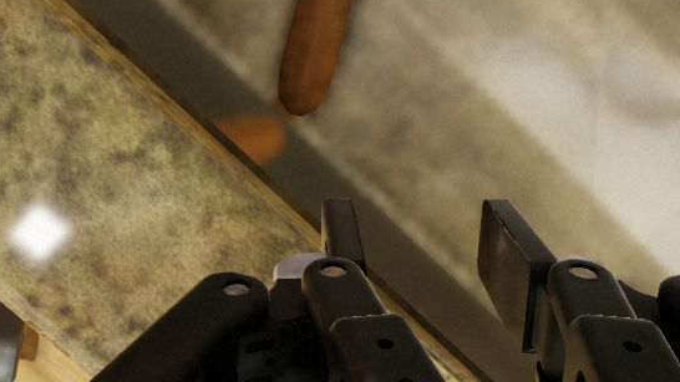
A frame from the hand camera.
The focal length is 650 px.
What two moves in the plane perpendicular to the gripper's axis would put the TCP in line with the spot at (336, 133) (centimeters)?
left by 0.8; down by 3.2

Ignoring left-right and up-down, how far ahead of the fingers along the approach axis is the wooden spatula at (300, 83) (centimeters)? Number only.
18.8

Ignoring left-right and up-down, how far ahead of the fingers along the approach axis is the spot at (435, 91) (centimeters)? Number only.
19.6

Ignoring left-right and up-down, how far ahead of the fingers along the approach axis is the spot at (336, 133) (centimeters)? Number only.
19.2

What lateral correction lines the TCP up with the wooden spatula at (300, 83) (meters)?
left by 0.029

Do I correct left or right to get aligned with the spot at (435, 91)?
right

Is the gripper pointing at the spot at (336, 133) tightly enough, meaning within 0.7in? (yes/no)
no

